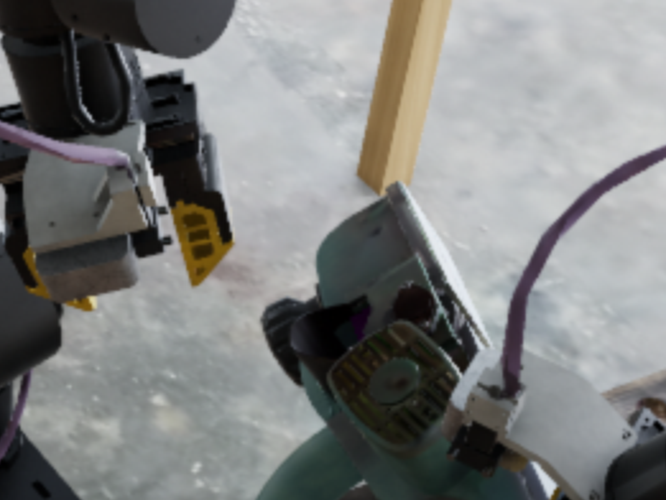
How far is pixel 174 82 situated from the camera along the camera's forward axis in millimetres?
1054

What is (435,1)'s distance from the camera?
233.1 centimetres

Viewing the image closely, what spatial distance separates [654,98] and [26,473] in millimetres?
1555

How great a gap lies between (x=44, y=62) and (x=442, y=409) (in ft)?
0.94

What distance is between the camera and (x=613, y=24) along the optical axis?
9.184 ft

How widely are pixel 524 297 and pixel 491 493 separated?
25.7 centimetres

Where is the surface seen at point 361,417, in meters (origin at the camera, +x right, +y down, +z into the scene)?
(0.015, 0.087, 1.158)

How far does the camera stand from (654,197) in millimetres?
2538

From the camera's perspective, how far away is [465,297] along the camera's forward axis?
130.8 centimetres

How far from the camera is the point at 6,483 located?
126.6 cm

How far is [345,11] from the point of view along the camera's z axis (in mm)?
2744

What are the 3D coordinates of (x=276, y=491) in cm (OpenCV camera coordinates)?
(-3.1, 13.5, 123.8)

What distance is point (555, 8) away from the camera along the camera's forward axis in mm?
2808

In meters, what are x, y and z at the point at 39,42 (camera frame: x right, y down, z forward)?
(-0.131, -0.092, 0.999)

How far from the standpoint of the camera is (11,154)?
1.03 meters
